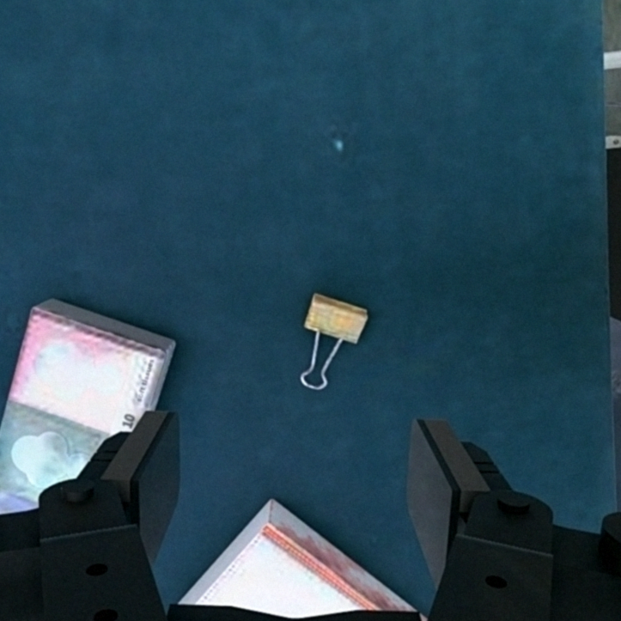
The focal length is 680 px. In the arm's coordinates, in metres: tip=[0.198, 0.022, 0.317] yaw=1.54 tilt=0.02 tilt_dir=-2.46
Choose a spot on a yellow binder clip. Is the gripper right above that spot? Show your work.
Yellow binder clip: at (325, 320)
Going straight down, the gripper lands at: (302, 286)
Gap right in the image ~ 0.015 m
Gap up in the image ~ -0.018 m
Image right, in the arm's axes = (cos(yaw), sin(yaw)) = (cos(1.54), sin(1.54)) = (0.031, 1.000)
Image up, in the arm's axes = (-sin(yaw), cos(yaw)) = (-1.000, 0.031)
Move = gap right * image right + gap up * image up = 0.015 * (0.031, 1.000) + (-0.018) * (-1.000, 0.031) = (0.018, 0.014) m
Goal = tip + move = (0.198, 0.022) + (0.018, 0.014) = (0.216, 0.036) m
Length of the move = sqrt(0.018**2 + 0.014**2) = 0.023 m
Lined up (within 0.02 m)? 0.023 >= 0.02, so no
